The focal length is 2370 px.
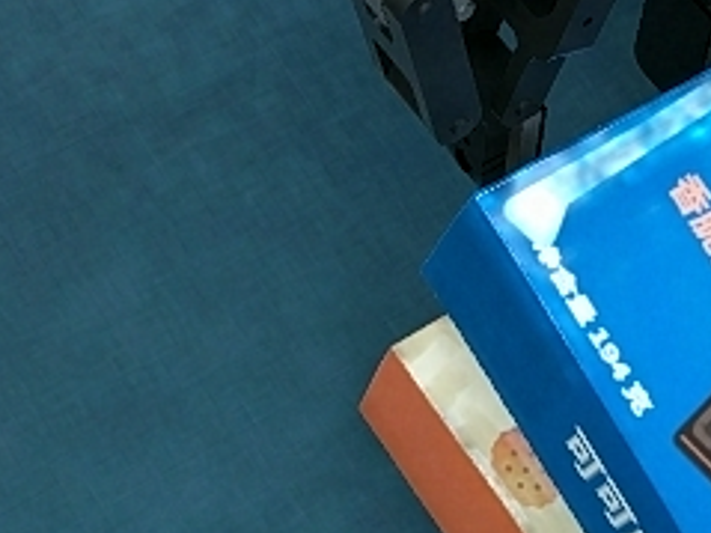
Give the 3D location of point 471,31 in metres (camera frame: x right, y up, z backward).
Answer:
(0.026, 0.052, -0.521)

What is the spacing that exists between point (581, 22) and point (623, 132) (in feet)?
0.133

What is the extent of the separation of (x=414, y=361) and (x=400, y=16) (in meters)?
0.163

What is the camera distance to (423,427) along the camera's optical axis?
2.023 ft

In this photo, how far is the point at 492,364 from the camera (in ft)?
1.815

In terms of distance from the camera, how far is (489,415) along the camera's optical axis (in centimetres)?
60.6

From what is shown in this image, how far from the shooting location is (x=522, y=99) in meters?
0.515

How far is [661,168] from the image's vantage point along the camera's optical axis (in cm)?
52.6

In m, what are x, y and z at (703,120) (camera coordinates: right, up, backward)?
(0.079, 0.033, -0.532)

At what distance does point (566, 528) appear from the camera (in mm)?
598

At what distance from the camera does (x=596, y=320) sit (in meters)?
0.512

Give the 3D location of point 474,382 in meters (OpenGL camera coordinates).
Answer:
(0.031, -0.030, -0.608)

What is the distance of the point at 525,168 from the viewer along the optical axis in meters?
0.519

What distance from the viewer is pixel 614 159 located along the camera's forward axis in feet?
1.719

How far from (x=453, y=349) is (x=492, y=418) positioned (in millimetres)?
21
